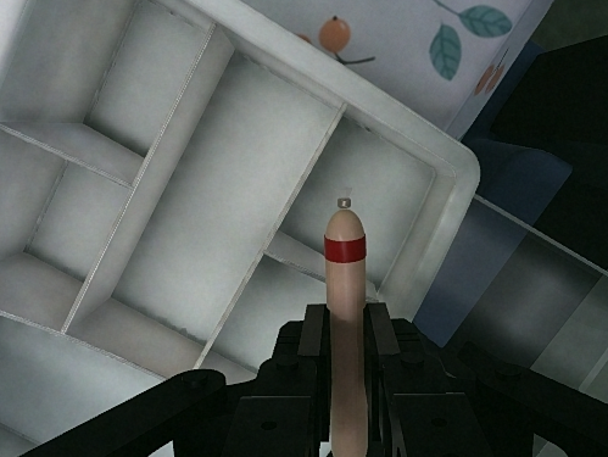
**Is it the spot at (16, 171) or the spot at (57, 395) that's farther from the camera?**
The spot at (57, 395) is the more distant one.

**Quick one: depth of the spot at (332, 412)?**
15.6 centimetres from the camera.

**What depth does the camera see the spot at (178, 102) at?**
I'd say 17.5 centimetres.

